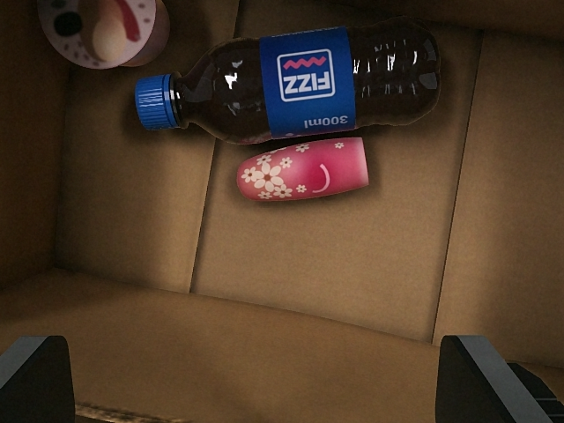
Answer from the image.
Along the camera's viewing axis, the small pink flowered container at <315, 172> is 29.4 cm out.
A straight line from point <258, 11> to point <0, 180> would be 17.3 cm long.
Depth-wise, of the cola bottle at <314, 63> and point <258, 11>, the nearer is the cola bottle at <314, 63>.
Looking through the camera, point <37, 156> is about 29.9 cm away.
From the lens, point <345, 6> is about 31.0 cm away.
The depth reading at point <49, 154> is 31.4 cm.
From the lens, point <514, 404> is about 7.5 cm away.
